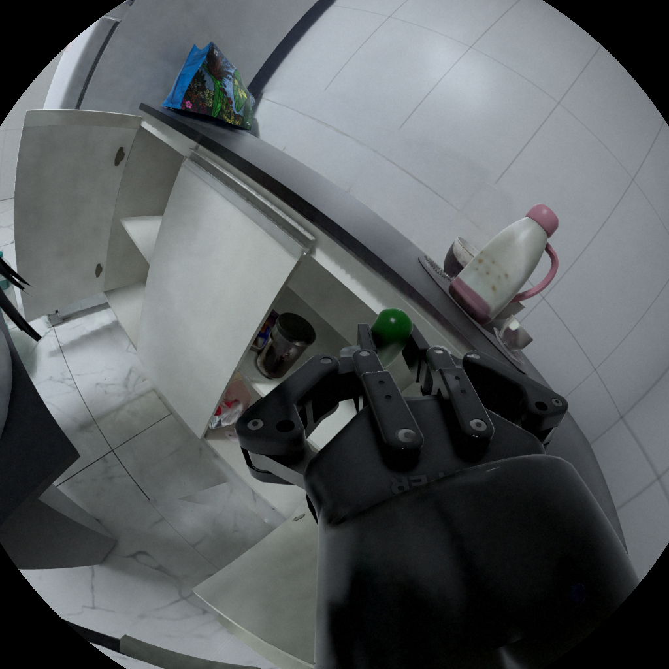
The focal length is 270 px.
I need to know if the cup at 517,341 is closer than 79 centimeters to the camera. Yes
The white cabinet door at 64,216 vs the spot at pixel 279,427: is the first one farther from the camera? Yes
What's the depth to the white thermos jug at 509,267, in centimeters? 37.3
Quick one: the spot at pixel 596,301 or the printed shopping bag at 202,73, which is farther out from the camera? spot at pixel 596,301
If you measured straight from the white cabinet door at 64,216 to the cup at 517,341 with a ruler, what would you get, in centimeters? 118.1
